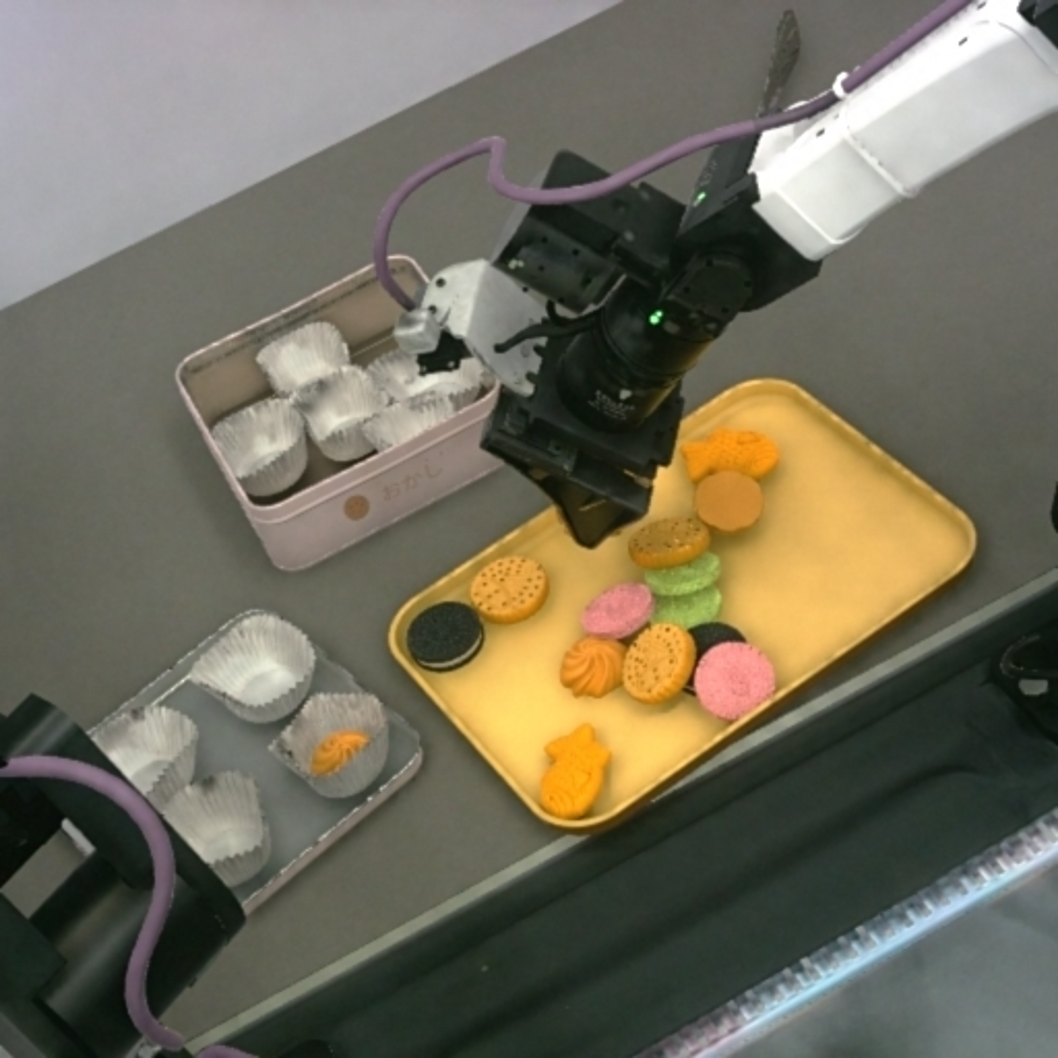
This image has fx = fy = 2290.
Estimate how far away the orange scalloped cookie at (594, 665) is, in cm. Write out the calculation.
True size ≈ 3.6 cm
Edges: (594, 636), (594, 697)
Size in the image = 697 - 636 = 61 px
Depth = focal length * true size / size in the image = 2290 * 3.6 / 61 = 135.1 cm
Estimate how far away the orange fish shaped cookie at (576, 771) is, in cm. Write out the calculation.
True size ≈ 3.2 cm
Edges: (549, 768), (603, 774)
Size in the image = sqrt((603 - 549)^2 + (774 - 768)^2) = 54 px
Depth = focal length * true size / size in the image = 2290 * 3.2 / 54 = 135.7 cm
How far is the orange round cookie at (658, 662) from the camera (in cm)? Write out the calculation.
True size ≈ 4.8 cm
Edges: (639, 702), (677, 626)
Size in the image = sqrt((677 - 639)^2 + (702 - 626)^2) = 85 px
Depth = focal length * true size / size in the image = 2290 * 4.8 / 85 = 129.3 cm
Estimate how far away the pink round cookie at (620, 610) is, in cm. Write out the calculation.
True size ≈ 4.5 cm
Edges: (584, 629), (652, 595)
Size in the image = sqrt((652 - 584)^2 + (629 - 595)^2) = 76 px
Depth = focal length * true size / size in the image = 2290 * 4.5 / 76 = 135.6 cm
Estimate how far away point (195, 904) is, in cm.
84.7
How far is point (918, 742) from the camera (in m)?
1.242
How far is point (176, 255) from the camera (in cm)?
173.1
